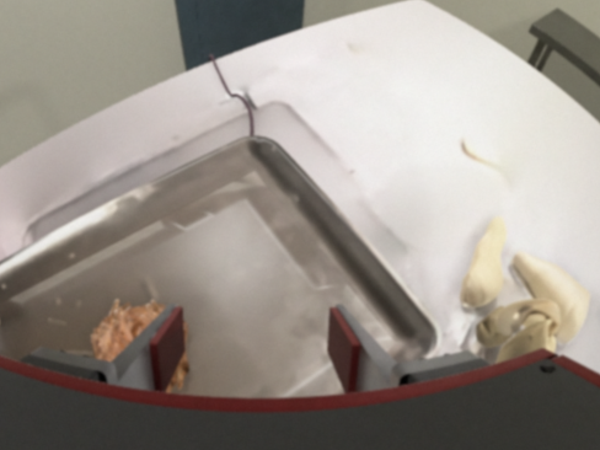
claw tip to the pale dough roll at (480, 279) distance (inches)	11.4
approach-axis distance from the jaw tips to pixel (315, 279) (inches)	3.5
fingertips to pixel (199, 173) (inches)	1.9 left, 3.1 up and 5.1 forward
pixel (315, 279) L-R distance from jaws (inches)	1.6 right
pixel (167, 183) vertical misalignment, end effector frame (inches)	2.8 up
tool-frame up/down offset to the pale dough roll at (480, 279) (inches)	1.3 down
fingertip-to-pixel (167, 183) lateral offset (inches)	2.9 left
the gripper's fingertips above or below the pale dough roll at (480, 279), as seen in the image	below
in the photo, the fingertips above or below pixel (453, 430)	above
